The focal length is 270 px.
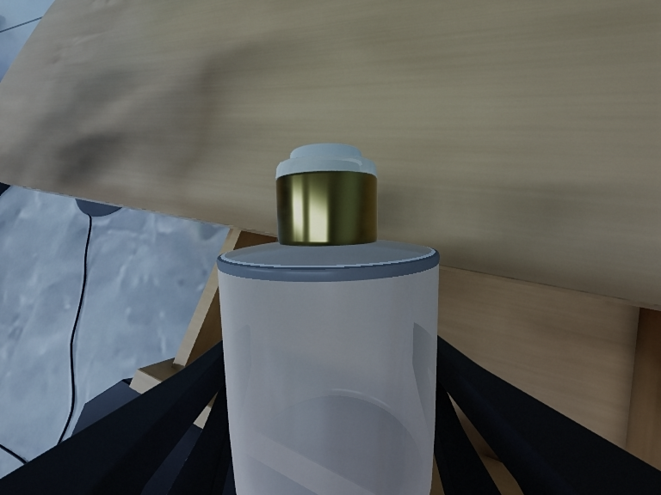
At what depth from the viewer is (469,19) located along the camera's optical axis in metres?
0.19

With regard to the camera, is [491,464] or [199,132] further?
[199,132]

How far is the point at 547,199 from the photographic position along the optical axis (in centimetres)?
14.1

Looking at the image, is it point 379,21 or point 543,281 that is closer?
point 543,281

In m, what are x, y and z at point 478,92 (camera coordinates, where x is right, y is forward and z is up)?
(0.095, 0.171, 0.100)

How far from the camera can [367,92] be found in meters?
0.20

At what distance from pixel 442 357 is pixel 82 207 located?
4.553ft

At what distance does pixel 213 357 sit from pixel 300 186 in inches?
2.18

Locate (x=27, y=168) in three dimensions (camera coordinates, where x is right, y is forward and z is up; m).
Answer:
(-0.378, 0.331, 0.098)

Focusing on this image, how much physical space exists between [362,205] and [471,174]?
0.381 ft

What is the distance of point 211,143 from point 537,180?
245mm

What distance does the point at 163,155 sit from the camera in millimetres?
254

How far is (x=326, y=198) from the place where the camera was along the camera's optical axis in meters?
0.07

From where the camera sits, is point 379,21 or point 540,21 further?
point 379,21

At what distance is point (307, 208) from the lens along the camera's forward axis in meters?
0.07

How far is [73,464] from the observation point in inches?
1.69

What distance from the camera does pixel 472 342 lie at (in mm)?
225

